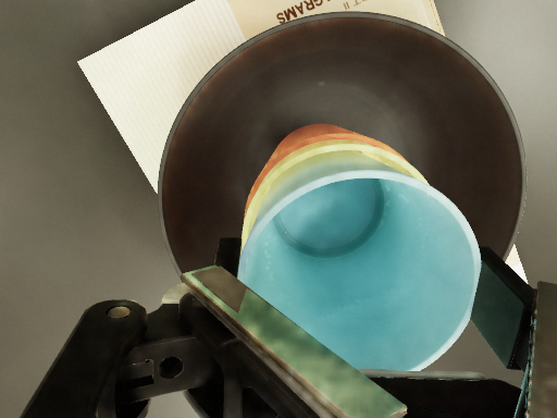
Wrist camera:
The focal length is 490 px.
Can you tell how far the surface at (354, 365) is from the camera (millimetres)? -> 174
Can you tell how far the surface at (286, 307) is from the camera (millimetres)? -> 190
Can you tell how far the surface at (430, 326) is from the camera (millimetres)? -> 171
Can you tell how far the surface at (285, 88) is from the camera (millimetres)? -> 265
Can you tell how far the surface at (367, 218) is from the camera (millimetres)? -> 231
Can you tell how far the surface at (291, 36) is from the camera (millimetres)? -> 221
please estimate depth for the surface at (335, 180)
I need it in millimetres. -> 141
